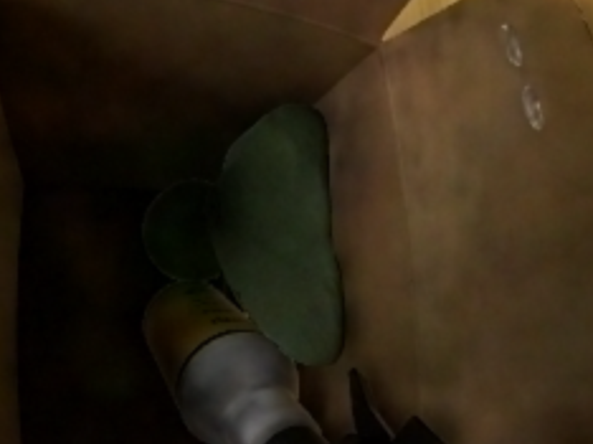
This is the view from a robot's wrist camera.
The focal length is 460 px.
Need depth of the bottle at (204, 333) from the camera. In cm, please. 23.1
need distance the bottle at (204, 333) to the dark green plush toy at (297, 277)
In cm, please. 6.2
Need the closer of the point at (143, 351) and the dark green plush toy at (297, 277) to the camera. dark green plush toy at (297, 277)
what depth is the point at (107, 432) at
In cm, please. 29.6
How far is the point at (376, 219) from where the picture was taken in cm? 18.8
